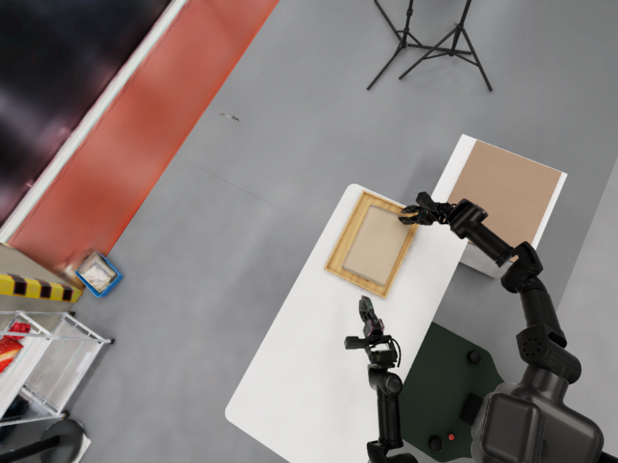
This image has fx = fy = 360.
Operator: Is the rack at (40, 358) less than 3.4 ft from the camera? Answer yes or no.
Robot: no
Operator: Tell me how far it is between the rack at (40, 358) and the container at (110, 270). Measure in feet. Round it.
Robot: 2 ft
Operator: the depth at the spot at pixel (477, 339), in feet? Round it.
Robot: 7 ft
